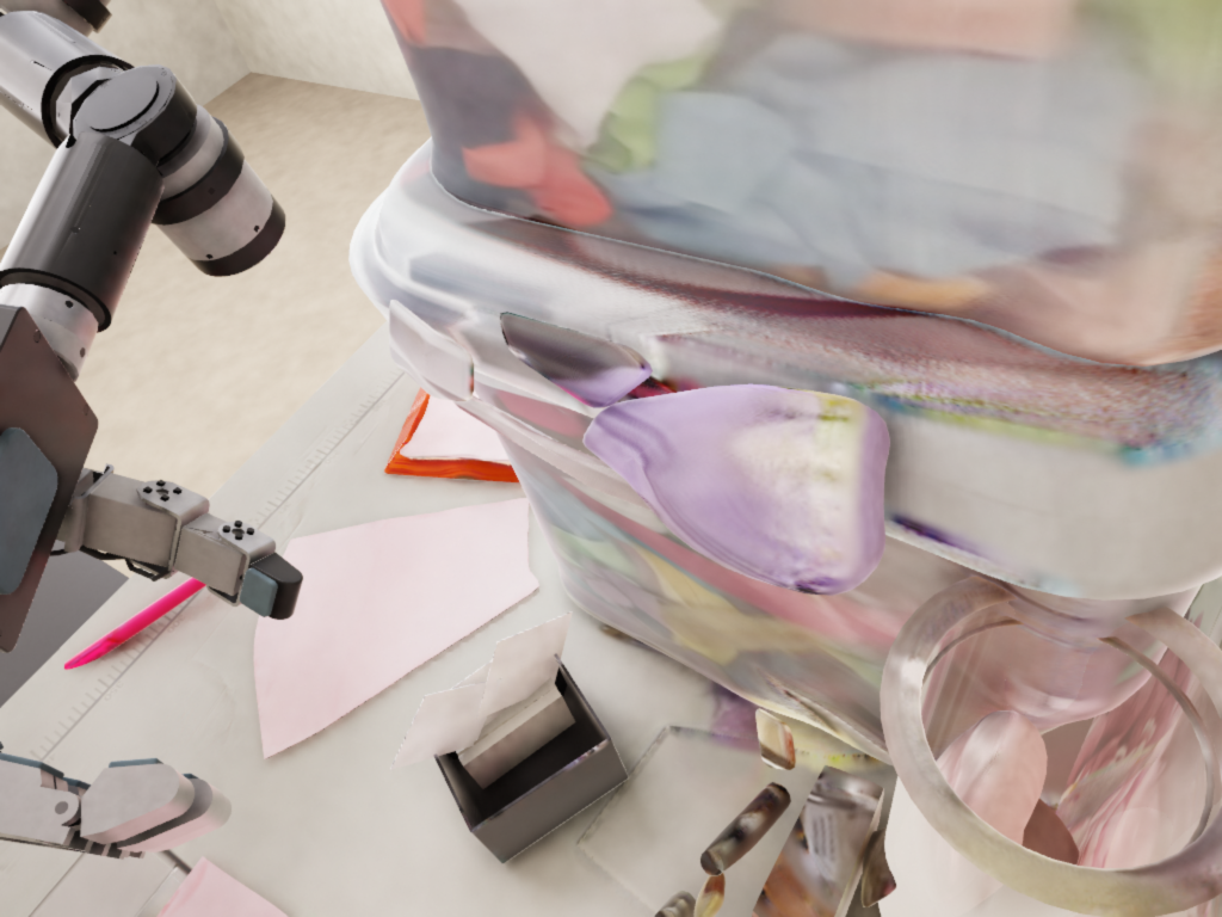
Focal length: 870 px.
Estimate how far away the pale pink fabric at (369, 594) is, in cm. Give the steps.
Real span ≈ 19.0 cm
Endpoints: (254, 669), (515, 499)
Apparent span = √((515 - 254)² + (669 - 499)²) = 311 px
Depth = focal length · real span / apparent span = 870 · 19.0 / 311 = 53.2 cm
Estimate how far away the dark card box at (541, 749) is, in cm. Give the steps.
Real span ≈ 7.9 cm
Endpoints: (458, 807), (595, 713)
Apparent span = √((595 - 458)² + (807 - 713)²) = 166 px
Depth = focal length · real span / apparent span = 870 · 7.9 / 166 = 41.4 cm
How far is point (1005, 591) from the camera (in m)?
0.255
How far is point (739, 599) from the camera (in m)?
0.372
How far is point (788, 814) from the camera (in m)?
0.422
